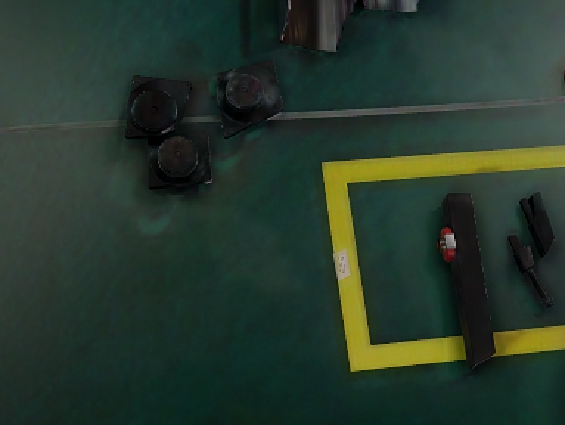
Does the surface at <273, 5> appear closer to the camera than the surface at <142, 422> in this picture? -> no
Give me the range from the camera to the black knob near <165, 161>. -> about 89.9 cm
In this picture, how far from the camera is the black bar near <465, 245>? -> about 90.2 cm
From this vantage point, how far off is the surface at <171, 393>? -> about 86.6 cm
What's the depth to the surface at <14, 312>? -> about 88.0 cm
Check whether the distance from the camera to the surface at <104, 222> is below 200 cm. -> yes
